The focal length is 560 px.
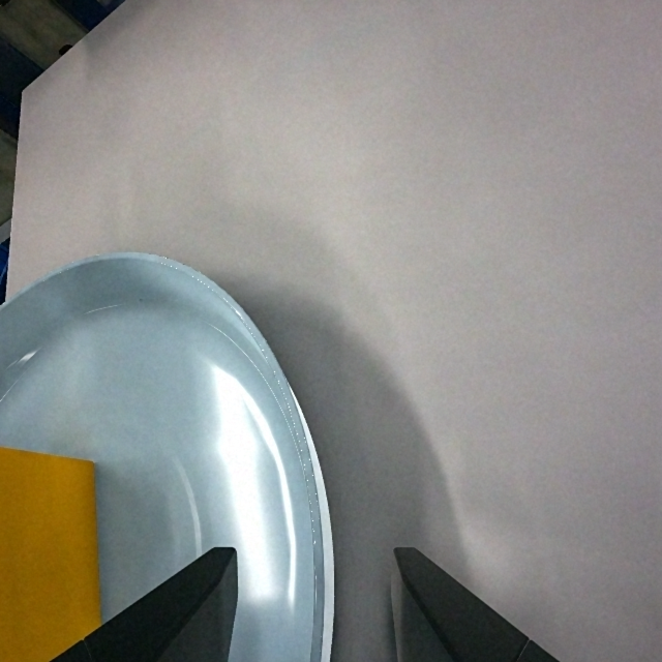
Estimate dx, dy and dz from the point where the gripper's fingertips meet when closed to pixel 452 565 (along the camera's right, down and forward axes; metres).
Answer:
(0.028, 0.003, 0.013)

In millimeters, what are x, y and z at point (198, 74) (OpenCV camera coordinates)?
(-53, -102, 225)

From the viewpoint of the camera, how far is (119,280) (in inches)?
6.90

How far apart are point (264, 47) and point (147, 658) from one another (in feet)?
0.666

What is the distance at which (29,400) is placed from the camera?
0.196m

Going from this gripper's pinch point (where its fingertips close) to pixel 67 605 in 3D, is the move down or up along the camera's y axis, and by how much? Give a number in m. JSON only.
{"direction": "down", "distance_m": 0.025}

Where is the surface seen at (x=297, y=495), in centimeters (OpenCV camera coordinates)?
(-0.8, 3.8, 13.1)

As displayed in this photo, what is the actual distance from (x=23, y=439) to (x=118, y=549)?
0.064 meters

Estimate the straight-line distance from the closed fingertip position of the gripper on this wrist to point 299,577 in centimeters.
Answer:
2.5

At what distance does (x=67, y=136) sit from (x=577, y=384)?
25.2 centimetres

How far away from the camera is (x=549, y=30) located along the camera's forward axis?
0.146m

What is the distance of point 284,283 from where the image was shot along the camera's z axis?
0.164 meters

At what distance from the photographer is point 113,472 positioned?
0.164 m

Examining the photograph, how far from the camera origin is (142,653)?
0.211 feet

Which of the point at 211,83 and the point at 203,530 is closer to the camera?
the point at 203,530

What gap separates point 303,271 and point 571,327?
7.4 centimetres

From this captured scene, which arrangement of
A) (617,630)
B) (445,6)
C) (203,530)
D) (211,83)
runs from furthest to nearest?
(211,83), (445,6), (203,530), (617,630)

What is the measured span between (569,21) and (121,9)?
9.03 inches

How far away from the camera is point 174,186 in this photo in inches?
8.17

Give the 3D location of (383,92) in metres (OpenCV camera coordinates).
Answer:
(0.016, -0.072, 0.169)

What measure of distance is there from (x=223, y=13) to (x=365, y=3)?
0.240ft

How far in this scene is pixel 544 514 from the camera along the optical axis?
0.109 metres

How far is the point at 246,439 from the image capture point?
14.4 centimetres

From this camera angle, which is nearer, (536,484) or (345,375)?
(536,484)

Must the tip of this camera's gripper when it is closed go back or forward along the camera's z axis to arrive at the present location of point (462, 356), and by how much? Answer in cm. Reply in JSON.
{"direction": "forward", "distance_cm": 2.6}

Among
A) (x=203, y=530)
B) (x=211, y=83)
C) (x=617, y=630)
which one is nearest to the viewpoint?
(x=617, y=630)
